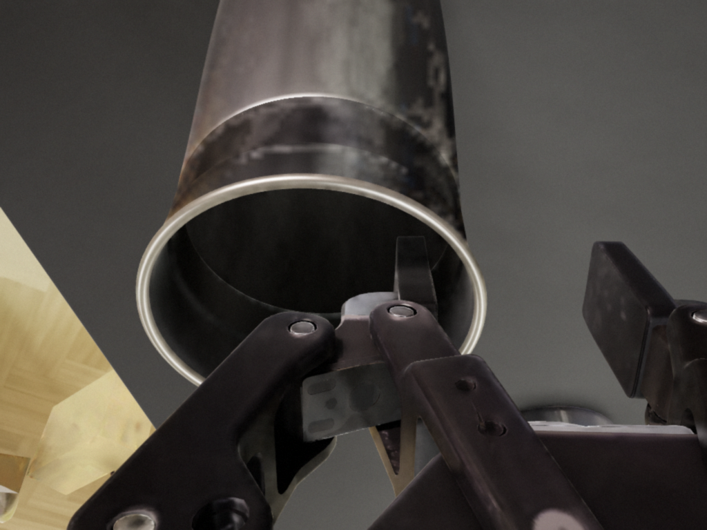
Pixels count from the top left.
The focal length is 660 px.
gripper has to go left to reach the surface at (49, 27)?
(A) Yes (B) No
A
For alignment with the surface at (194, 70), would you move the gripper left or right?
(A) left (B) right
A
How much reach is still needed along the approach axis to get level with the surface at (162, 154)?
(A) 152.6 cm (B) 43.6 cm (C) 81.6 cm (D) 23.3 cm
D
How far forward must the end effector still travel before its fingertips draw level with the surface at (49, 27)?
(A) 43.9 cm (B) 20.8 cm
B
